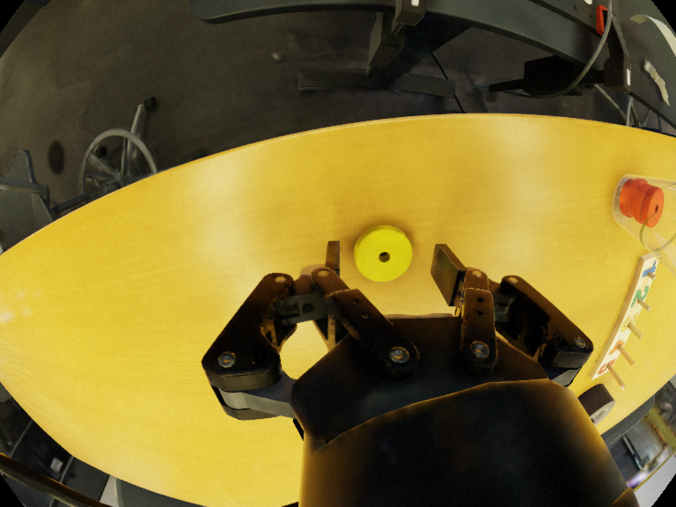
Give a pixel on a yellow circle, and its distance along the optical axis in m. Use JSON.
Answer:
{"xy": [379, 237], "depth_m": 0.170}

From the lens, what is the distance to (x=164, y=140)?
1.03 m

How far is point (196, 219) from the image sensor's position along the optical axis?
173 millimetres

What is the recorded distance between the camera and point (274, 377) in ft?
0.24

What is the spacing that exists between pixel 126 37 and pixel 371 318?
1.66 metres

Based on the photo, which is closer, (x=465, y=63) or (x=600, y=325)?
(x=600, y=325)

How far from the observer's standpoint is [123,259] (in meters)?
0.18

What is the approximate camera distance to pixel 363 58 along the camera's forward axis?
0.92 metres

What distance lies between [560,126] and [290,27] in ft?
3.76

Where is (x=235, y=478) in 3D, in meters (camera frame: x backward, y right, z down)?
(-0.385, -0.197, 0.432)

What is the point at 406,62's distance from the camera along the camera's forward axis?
2.012 ft

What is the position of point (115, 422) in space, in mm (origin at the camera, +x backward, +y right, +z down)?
(-325, -408, 311)

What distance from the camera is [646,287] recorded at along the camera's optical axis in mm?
198

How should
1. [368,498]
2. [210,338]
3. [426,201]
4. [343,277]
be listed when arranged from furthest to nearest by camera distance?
[210,338], [343,277], [426,201], [368,498]

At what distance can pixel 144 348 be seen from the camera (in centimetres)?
22.8

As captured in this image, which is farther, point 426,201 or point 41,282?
point 41,282

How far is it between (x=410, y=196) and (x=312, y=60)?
106.7 cm

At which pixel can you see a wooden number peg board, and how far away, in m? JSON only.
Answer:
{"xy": [627, 314], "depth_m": 0.215}

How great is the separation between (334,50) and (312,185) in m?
1.07
